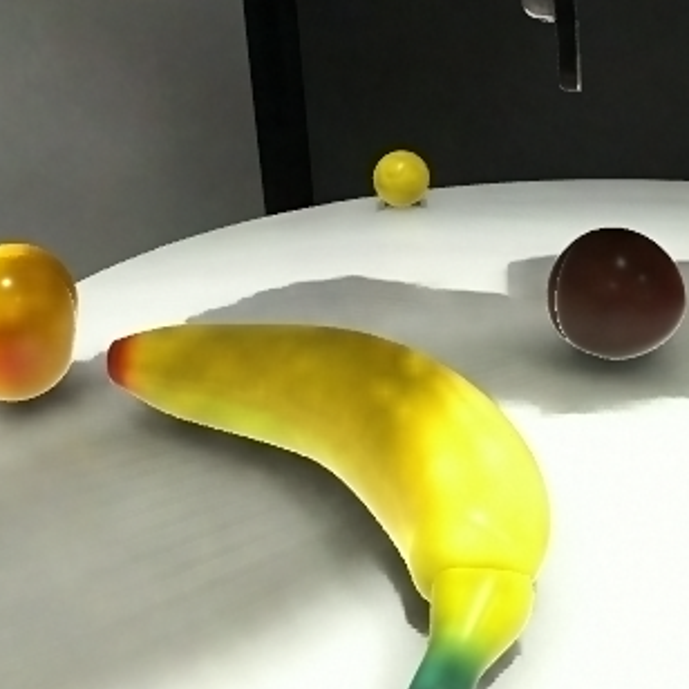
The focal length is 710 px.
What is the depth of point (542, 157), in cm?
106.2
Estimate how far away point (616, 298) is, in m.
0.220
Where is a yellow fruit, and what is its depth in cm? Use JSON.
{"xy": [25, 314], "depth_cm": 23.1}
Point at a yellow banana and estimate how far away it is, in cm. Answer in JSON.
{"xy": [455, 522], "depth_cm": 11.6}
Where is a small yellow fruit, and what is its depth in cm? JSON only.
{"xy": [392, 180], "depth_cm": 62.8}
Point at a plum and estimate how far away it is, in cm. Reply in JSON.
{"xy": [614, 271], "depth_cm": 22.1}
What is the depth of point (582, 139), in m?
1.007
